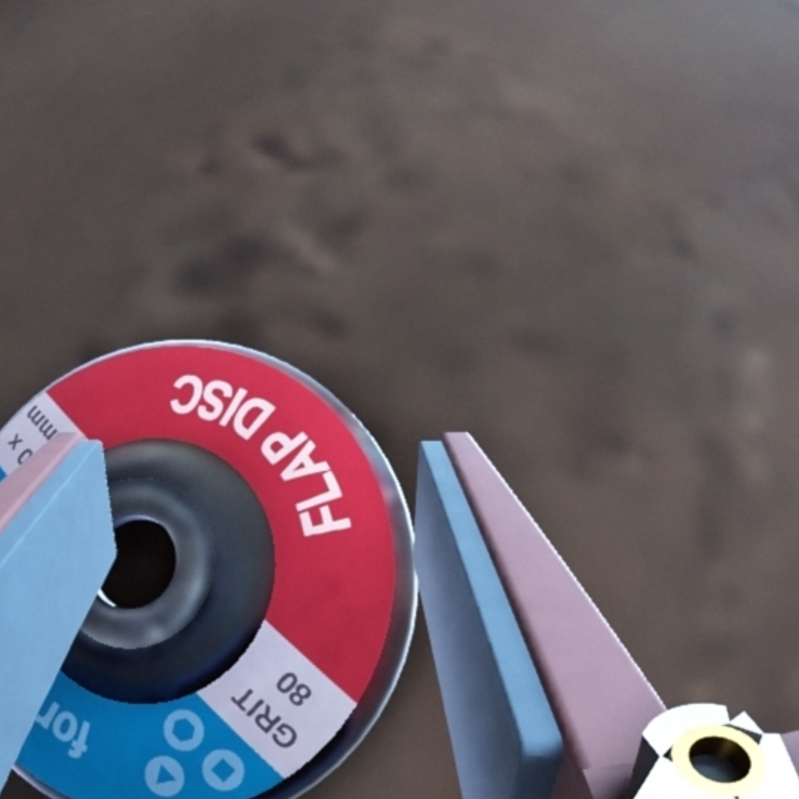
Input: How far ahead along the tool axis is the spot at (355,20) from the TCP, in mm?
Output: Roughly 115 millimetres
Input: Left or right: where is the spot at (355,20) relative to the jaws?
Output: Right
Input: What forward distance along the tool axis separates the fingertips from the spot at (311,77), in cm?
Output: Roughly 9.9 centimetres
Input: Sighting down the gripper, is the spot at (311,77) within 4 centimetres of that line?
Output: No
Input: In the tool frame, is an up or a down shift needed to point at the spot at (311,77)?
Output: Up
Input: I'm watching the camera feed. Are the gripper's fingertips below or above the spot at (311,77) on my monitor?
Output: Below
